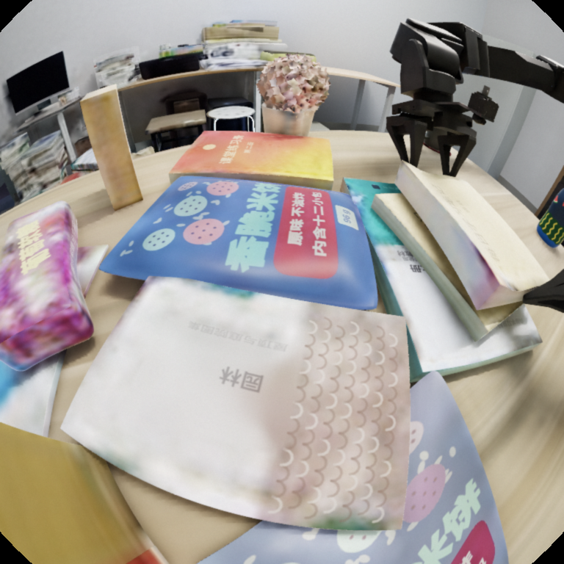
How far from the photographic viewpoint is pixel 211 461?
11.6 cm

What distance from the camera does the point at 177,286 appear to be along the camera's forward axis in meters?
0.195

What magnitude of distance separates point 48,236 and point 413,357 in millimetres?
359

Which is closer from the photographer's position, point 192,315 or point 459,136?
point 192,315

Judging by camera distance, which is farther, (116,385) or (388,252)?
(388,252)

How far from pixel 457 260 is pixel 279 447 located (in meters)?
0.200

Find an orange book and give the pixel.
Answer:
(302,156)

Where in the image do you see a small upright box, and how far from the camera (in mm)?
(118, 169), 255 mm

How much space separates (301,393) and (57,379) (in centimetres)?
20.4

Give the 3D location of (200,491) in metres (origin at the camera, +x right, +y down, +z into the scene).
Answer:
(-0.044, 0.113, 0.103)

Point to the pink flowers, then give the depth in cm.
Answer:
(292, 93), 33.2 cm

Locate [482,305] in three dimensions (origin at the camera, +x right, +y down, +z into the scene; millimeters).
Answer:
(157, 19, 161)

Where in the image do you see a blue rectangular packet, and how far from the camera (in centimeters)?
[207, 230], 22.6 centimeters

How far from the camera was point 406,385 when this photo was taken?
0.149m

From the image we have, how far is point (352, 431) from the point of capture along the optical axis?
13.3 centimetres

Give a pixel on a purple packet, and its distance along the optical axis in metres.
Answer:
(54, 290), 0.149 metres

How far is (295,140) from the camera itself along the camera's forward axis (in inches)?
15.05

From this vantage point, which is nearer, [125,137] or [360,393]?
[360,393]

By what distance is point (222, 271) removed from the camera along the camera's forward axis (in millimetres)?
204

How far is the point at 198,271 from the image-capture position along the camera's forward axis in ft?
0.665

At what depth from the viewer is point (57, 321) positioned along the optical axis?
0.140m

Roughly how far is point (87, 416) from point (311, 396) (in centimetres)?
14.6
